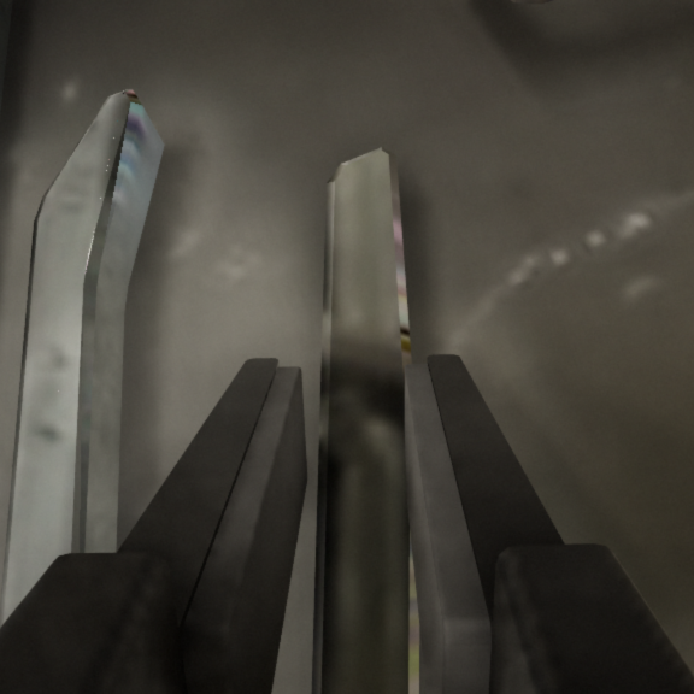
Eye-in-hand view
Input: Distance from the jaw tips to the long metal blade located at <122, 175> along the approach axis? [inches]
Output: 0.8 in or so.
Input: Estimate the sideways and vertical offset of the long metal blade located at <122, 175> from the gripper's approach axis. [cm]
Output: The gripper should go 3.6 cm to the left and 3.1 cm up.
